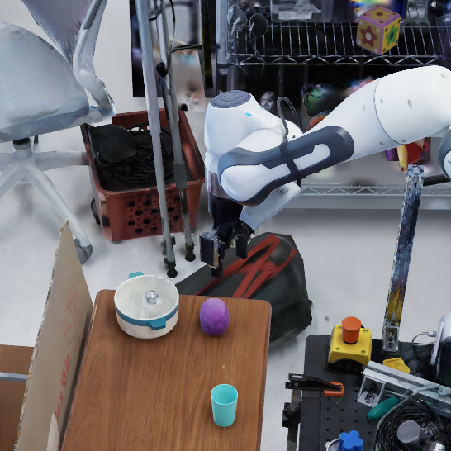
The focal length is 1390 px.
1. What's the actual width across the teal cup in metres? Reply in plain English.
It measures about 0.04 metres.
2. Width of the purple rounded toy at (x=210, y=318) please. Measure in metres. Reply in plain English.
It's about 0.06 metres across.
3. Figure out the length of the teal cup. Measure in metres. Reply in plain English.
Somewhere around 0.08 metres.
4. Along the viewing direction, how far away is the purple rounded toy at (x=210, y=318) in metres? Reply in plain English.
2.65 metres or so.
